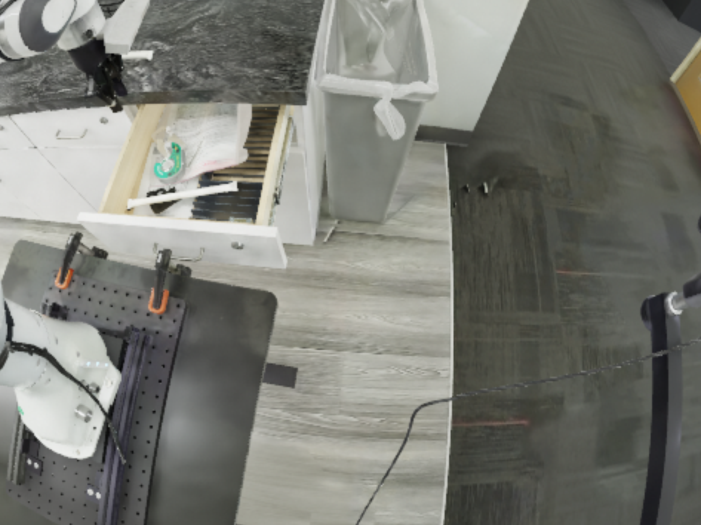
What distance is the cabinet door @ (48, 203) from the camera at?
around 1220 millimetres
Quick one: depth of the clear bin liner @ (391, 31)?
around 1006 millimetres
What is the distance between the camera and the open drawer @ (114, 220)?
around 636 millimetres
How far does the kitchen drawer @ (6, 126) sit from the cabinet door @ (48, 203)?
around 526 millimetres
How far does the camera sit from point (309, 307)?
around 1427 millimetres
is the kitchen drawer @ (6, 126) nearer to camera compared to point (498, 120)
yes
depth of point (566, 491)
around 1198 millimetres
